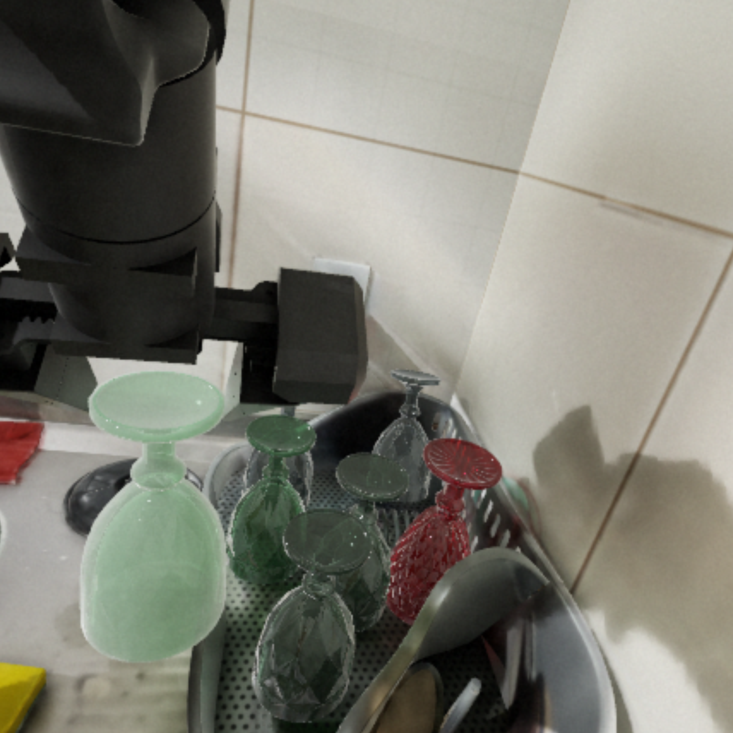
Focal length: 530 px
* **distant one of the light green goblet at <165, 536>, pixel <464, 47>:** Pixel <464, 47>
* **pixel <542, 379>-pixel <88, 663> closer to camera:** Pixel <88, 663>
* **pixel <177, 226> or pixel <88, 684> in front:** Pixel <177, 226>
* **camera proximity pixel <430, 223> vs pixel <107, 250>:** Pixel <107, 250>
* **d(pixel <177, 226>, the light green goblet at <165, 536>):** 19.4 cm
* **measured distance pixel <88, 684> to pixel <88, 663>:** 1.8 cm
